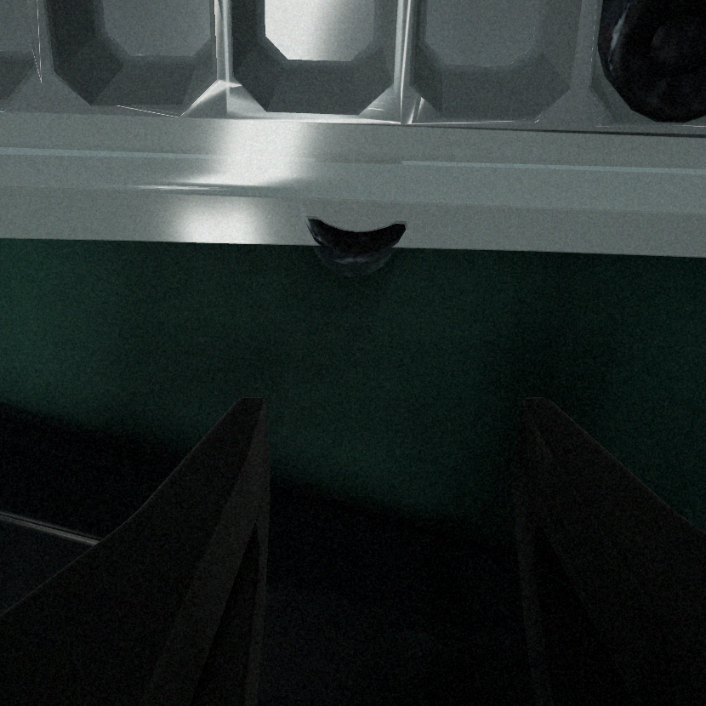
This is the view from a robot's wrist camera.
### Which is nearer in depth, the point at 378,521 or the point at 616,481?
the point at 616,481

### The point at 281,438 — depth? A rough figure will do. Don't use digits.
six inches

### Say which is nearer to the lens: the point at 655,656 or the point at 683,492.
the point at 655,656

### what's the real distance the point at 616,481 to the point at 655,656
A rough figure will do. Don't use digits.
one inch

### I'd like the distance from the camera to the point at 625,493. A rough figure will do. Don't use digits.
three inches

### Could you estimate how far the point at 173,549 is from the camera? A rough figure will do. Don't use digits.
three inches

